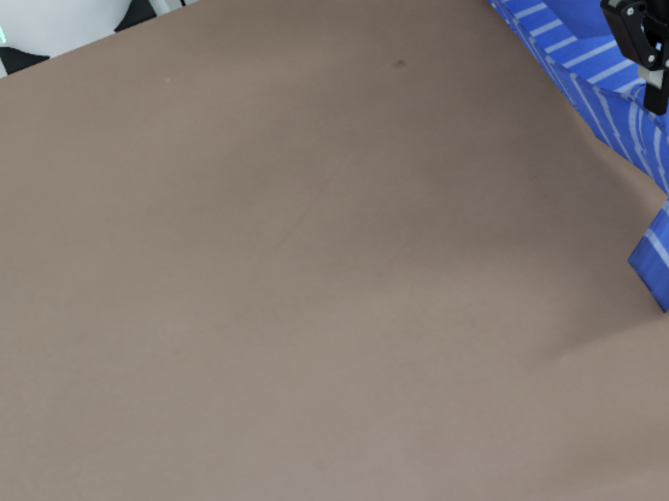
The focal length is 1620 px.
How far does the camera sit from pixel (148,444)? No need to be exact.
=> 131 cm
Camera-to-pixel (444,283) range? No need to be exact.
=> 136 cm
Depth estimate for pixel (335,337), please. No need to be exact.
=> 134 cm
